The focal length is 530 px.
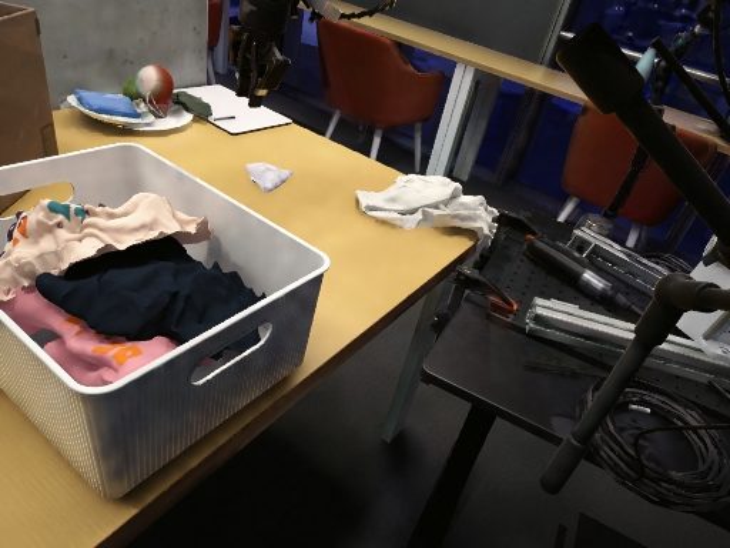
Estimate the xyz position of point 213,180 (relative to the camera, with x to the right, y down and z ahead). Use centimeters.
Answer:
(-29.9, -18.4, 103.4)

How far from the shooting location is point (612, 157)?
88.77 inches

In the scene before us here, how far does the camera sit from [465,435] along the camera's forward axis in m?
1.047

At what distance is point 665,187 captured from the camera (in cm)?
219.6

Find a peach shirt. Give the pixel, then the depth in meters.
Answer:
(67, 229), 0.565 meters

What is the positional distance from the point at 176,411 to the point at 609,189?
230.5 centimetres

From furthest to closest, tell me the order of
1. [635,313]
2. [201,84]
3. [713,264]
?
[201,84] > [635,313] > [713,264]

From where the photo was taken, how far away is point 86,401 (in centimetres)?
40.0

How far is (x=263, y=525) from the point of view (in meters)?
1.242

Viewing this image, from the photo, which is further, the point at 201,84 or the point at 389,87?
the point at 389,87

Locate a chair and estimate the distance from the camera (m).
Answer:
[382,72], 2.492 m

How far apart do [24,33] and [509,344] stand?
860 millimetres

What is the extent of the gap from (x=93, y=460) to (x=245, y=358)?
16.0 cm

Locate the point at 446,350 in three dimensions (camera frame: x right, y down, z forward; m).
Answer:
(0.109, 0.101, 0.697)

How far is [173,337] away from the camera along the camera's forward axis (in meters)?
0.563

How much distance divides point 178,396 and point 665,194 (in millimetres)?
2296

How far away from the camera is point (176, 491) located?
1.710 ft

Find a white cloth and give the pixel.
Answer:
(402, 210)

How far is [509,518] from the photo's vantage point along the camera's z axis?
138.1 centimetres

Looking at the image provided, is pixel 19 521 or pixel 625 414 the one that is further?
pixel 625 414
